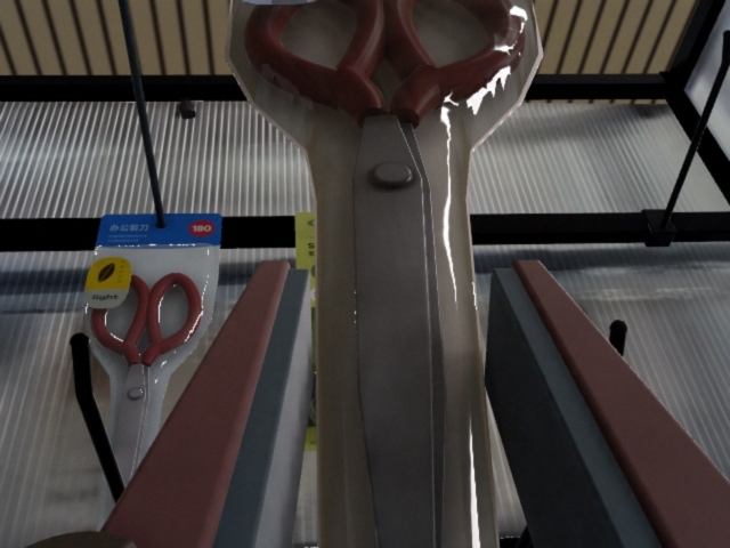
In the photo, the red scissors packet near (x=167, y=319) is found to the left of the gripper.
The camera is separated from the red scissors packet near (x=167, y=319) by 436 millimetres.
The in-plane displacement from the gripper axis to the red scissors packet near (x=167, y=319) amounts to 124 millimetres left and 136 millimetres down.
